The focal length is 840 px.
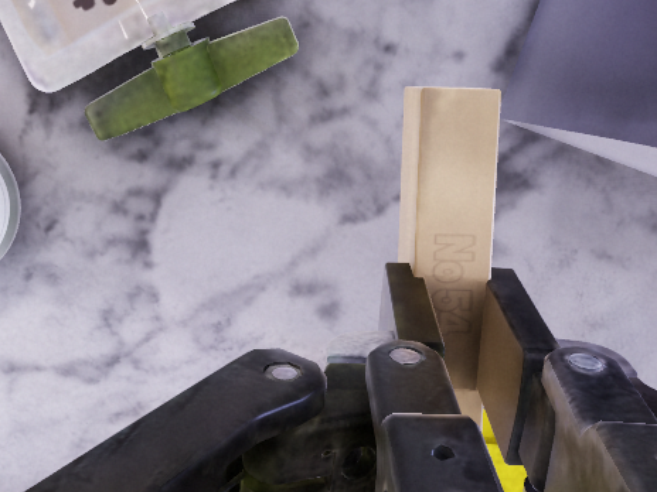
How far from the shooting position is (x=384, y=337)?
14.1cm

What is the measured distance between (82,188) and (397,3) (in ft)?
0.355

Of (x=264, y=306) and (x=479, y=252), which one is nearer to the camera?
(x=479, y=252)

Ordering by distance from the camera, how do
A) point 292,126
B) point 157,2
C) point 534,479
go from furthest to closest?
point 292,126, point 157,2, point 534,479

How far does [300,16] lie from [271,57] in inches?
0.82

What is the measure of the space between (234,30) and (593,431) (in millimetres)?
175

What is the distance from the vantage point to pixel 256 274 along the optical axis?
0.258 metres

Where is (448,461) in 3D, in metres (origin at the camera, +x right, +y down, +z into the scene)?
(0.013, 0.024, 0.093)

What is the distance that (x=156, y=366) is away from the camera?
0.262m

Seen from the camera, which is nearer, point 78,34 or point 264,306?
point 78,34

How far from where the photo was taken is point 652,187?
0.854 feet

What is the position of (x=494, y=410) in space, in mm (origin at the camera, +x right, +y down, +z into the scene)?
(29, 29, 149)

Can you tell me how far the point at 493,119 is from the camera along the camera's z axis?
0.154m

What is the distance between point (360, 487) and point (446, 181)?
0.059 meters

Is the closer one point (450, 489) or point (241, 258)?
point (450, 489)

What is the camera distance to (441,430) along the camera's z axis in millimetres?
99

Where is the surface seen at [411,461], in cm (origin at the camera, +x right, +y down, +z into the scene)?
(0.9, 2.3, 9.3)

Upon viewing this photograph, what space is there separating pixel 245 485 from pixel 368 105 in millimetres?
151

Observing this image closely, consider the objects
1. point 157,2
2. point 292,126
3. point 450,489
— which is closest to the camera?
point 450,489

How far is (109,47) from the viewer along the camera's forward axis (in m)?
0.232

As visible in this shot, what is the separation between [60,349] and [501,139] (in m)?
0.149

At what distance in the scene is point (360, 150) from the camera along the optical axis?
25.3cm

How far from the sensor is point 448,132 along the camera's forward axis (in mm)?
154
